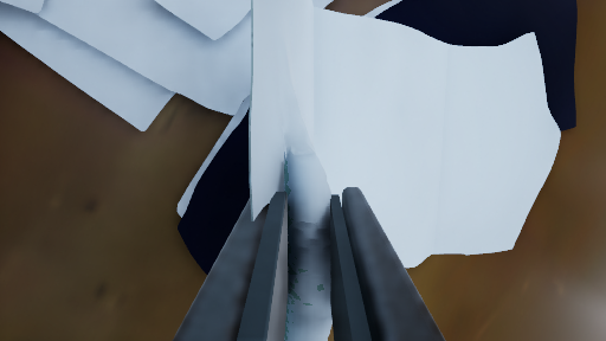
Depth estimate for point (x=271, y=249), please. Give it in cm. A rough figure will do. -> 5 cm
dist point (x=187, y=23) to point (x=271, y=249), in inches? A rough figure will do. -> 8 in
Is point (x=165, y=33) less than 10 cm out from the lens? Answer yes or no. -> No
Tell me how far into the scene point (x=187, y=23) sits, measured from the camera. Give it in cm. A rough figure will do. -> 23 cm
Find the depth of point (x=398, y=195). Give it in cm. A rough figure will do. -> 29 cm
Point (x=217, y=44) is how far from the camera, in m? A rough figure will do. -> 0.24 m
